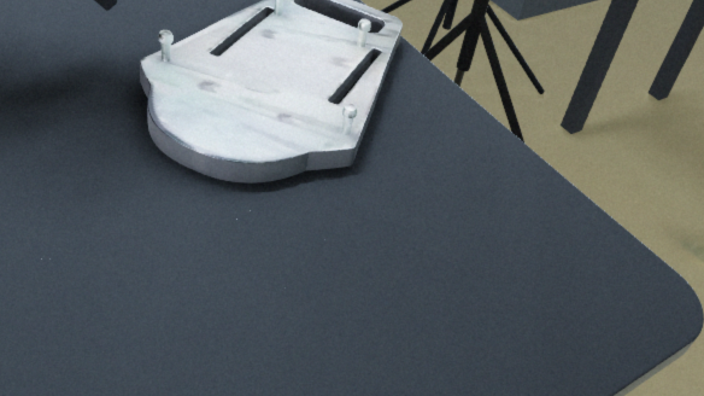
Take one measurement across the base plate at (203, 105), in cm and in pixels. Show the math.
Real size ≈ 17.6 cm
Opposite edges: (159, 41), (368, 121)
Size in the image = sqrt((368 - 159)^2 + (121 - 41)^2) = 224 px
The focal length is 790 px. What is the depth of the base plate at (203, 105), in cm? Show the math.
Depth = focal length * real size / size in the image = 790 * 17.6 / 224 = 62.1 cm
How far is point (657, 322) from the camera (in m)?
0.563
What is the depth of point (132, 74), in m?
0.647
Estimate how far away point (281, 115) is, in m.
0.612
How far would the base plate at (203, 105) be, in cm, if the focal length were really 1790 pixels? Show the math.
Depth = focal length * real size / size in the image = 1790 * 17.6 / 224 = 140.6 cm
